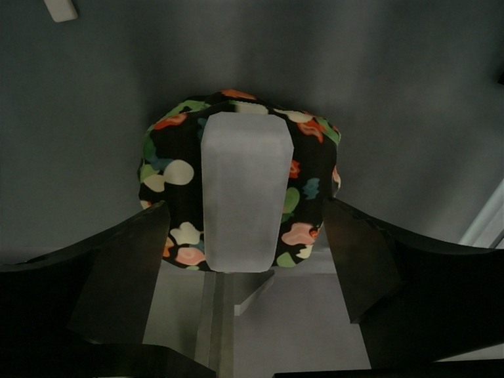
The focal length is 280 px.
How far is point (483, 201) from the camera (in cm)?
24.6
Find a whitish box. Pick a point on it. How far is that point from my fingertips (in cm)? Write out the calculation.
Where the fingertips would meet: pixel (244, 194), depth ≈ 14.6 cm
Whitish box: pixel (265, 152), depth ≈ 11.6 cm
Forward = object depth - fingertip depth = 11.6 - 14.6 = -3.0 cm
Right of the fingertips ≈ 0.9 cm
Down from the fingertips ≈ -1.8 cm
Distance = √(forward² + right² + down²) = √((-3.0)² + 0.9² + (-1.8)²) = 3.6 cm
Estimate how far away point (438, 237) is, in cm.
26.9
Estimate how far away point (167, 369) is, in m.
0.032
